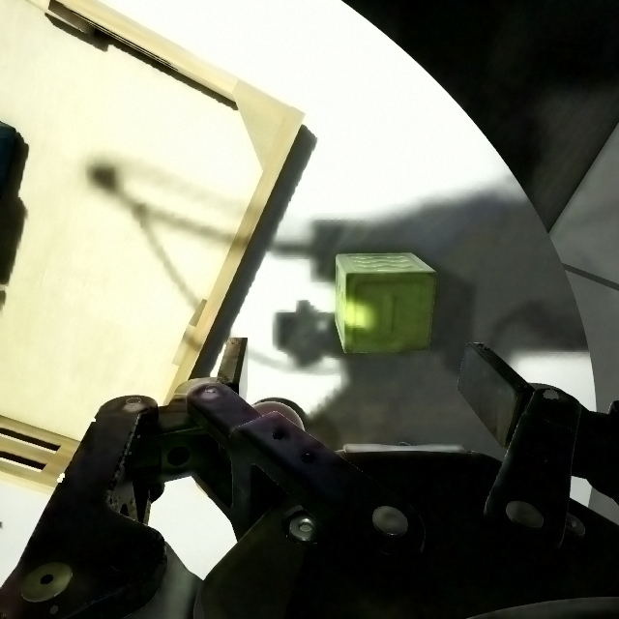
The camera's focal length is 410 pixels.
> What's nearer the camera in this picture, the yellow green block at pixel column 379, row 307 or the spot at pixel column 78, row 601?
It's the spot at pixel column 78, row 601.
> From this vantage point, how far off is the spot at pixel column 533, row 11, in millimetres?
About 878 millimetres from the camera.
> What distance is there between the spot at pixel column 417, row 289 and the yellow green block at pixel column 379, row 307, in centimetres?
Approximately 2.5 centimetres.
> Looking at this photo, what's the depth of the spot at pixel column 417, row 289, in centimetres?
That's 25.0 centimetres.
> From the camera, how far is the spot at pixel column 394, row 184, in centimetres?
It's 28.0 centimetres away.
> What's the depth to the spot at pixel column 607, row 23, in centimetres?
About 89.4 centimetres.
